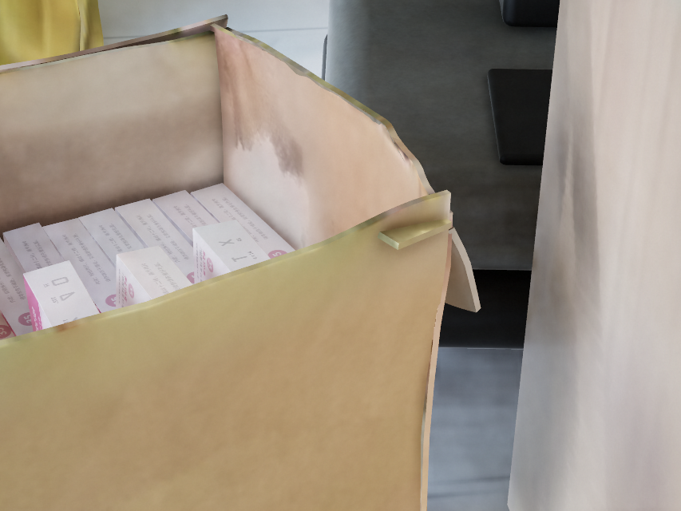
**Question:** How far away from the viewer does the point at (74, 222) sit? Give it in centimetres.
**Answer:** About 102.6 cm.

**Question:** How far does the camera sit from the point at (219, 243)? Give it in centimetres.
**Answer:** About 89.3 cm.

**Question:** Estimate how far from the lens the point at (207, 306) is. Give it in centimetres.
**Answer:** About 74.0 cm.

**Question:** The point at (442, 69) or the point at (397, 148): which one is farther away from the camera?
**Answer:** The point at (442, 69).

